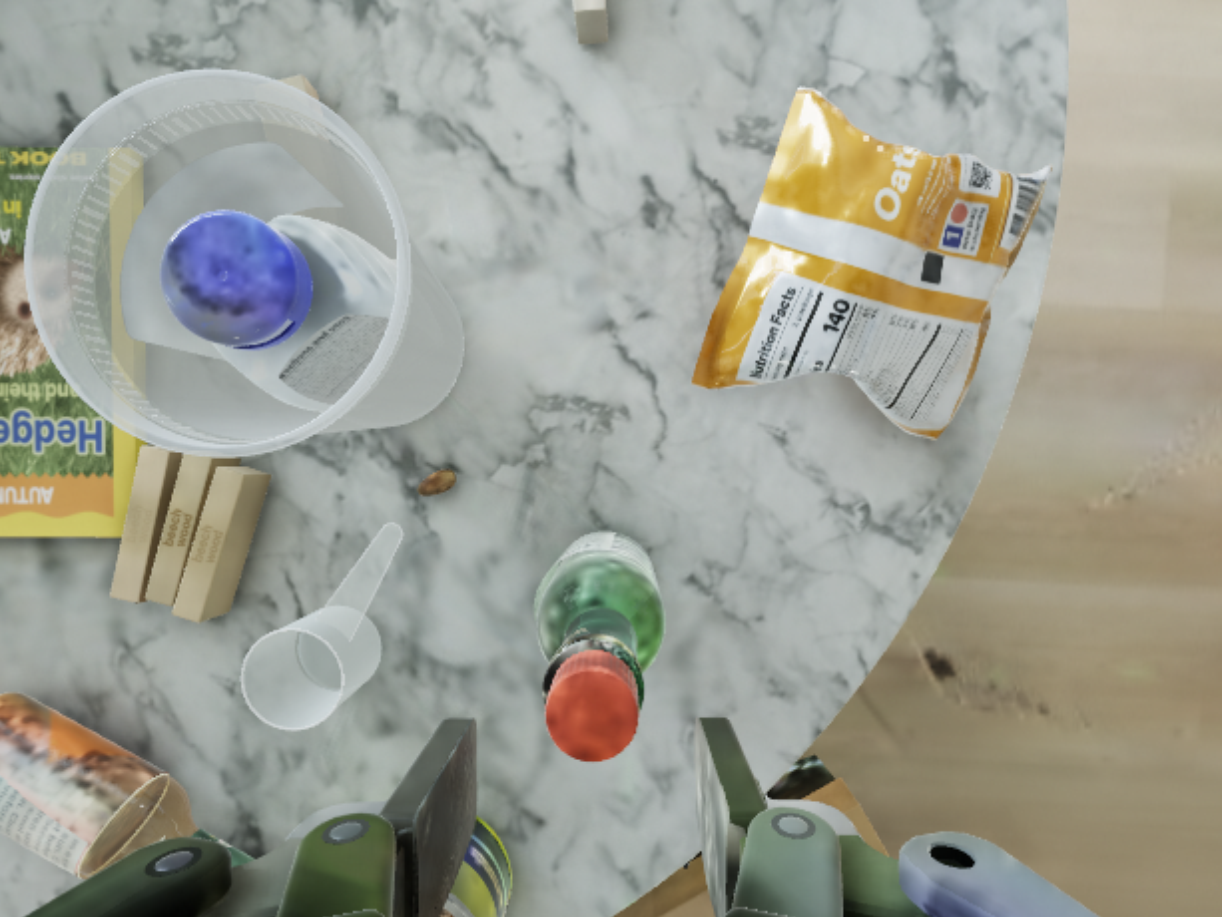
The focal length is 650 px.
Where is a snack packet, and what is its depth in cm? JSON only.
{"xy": [923, 246], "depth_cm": 25.5}
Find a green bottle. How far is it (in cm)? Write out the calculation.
Location: (597, 603)
Edge pixels: (536, 620), (665, 620)
Size in the image = 665 - 536 = 129 px
Real size ≈ 4.7 cm
Distance from the camera = focal length * real size / size in the image = 650 * 4.7 / 129 = 23.7 cm
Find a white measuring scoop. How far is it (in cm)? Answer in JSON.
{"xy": [282, 672], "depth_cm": 32.2}
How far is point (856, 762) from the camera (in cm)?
109.6
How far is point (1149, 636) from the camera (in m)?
1.09
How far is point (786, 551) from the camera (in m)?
0.34
